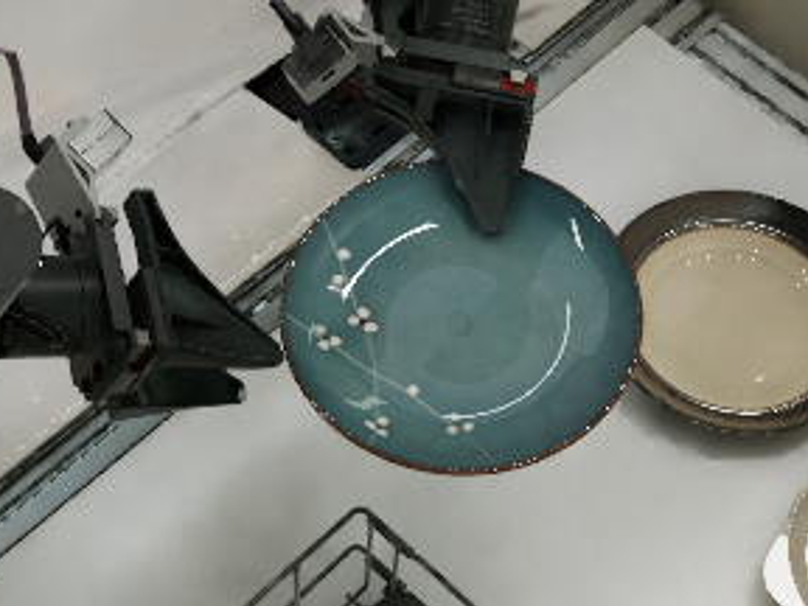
Q: is the teal plate at pixel <478, 394> thinner than 30 cm across
Yes or no?
A: Yes
Q: depth from camera for the dark-rimmed cream plate at pixel <728, 293>
A: 127.2 cm
Q: Please compute the straight-line distance between the dark-rimmed cream plate at pixel <728, 293> and the teal plate at pixel <478, 394>.
A: 44.7 cm
Q: Find the distance between the teal plate at pixel <478, 394> and the camera.
A: 90.7 cm
Q: What is the depth value of the grey wire dish rack?
A: 107.2 cm
